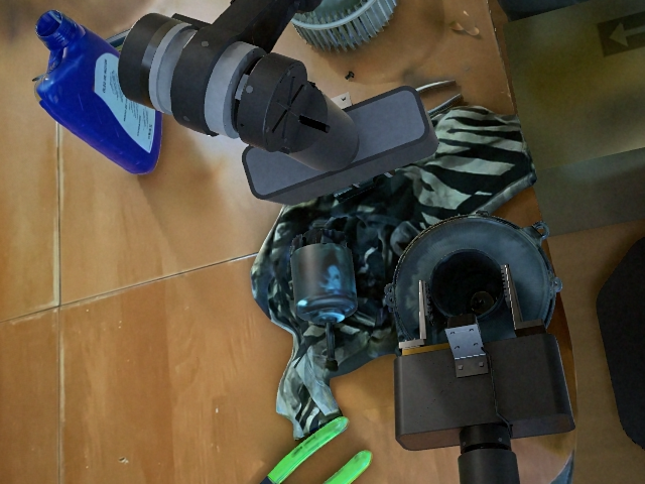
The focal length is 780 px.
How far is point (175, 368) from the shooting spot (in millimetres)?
928

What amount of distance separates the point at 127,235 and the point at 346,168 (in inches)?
19.75

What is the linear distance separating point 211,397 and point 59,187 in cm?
39.3

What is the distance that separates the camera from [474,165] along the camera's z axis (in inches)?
34.14

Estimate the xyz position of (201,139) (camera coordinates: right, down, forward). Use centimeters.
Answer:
(-15.9, -13.4, 102.5)

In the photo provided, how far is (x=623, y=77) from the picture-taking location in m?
1.411

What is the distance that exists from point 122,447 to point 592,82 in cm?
103.3

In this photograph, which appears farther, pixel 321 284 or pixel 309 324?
pixel 309 324

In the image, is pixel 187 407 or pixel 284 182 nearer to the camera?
pixel 284 182

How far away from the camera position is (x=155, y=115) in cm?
103.2

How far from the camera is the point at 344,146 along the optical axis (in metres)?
0.546

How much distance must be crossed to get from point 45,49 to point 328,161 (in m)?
0.799

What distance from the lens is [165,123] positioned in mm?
1054

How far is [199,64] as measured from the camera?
0.442 metres

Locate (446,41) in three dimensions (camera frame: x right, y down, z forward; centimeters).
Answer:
(14.9, -24.0, 94.1)

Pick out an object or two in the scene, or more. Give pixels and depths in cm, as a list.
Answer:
- grey motor [314,257]: 81.8 cm
- blue oil bottle [97,92]: 91.5 cm
- green handled wire stripper [298,452]: 83.0 cm

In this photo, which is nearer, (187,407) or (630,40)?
(187,407)

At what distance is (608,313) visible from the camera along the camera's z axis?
5.277ft
